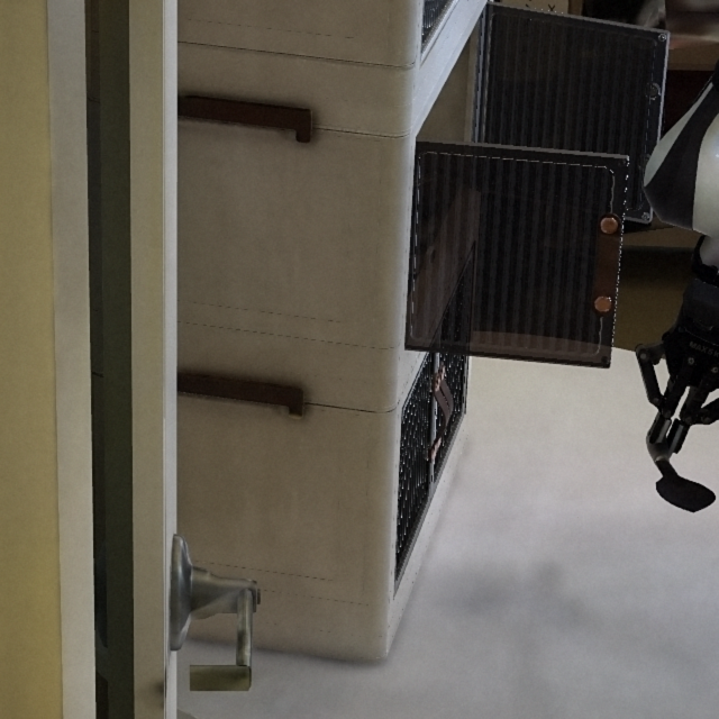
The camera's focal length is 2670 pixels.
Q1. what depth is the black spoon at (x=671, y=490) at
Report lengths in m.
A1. 2.52 metres.

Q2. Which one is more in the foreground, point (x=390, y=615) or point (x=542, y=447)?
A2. Point (x=390, y=615).

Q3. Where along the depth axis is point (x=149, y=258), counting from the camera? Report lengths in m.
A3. 1.89 metres.

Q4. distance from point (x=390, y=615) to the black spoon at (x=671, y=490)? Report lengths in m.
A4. 0.29 metres.

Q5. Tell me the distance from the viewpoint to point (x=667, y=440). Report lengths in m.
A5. 2.65 metres.

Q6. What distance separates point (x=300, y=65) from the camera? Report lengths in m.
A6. 2.27 metres.

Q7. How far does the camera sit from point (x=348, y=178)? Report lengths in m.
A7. 2.31 metres.

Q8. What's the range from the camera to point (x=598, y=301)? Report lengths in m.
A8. 2.37 metres.

